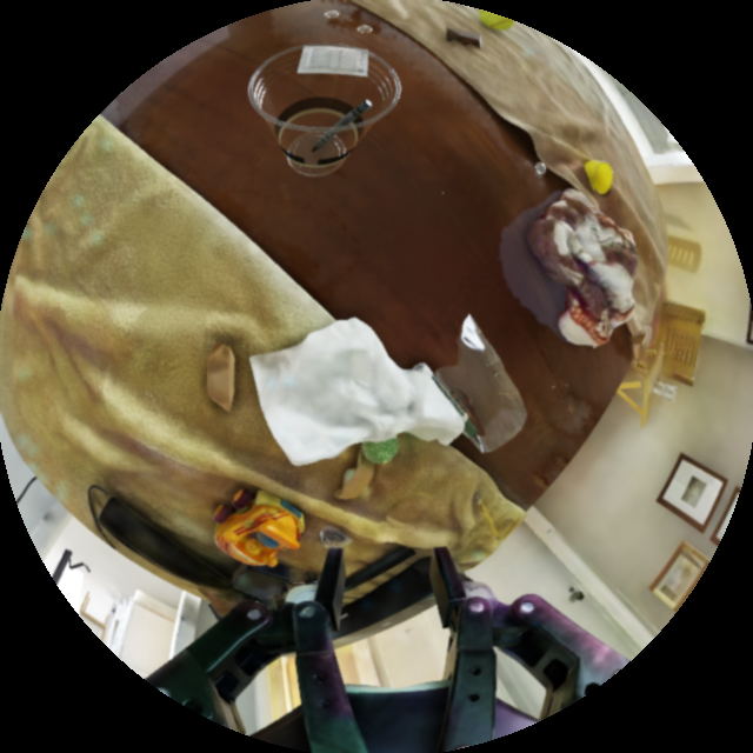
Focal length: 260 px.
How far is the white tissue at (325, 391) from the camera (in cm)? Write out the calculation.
Real size ≈ 15.9 cm
Edges: (260, 400), (430, 377)
Apparent size = sqrt((430 - 260)^2 + (400 - 377)^2) = 172 px
Depth = focal length * real size / apparent size = 260 * 15.9 / 172 = 24.0 cm
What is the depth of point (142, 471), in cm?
21.1
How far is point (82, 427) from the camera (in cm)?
17.9
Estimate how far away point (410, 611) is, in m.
0.337
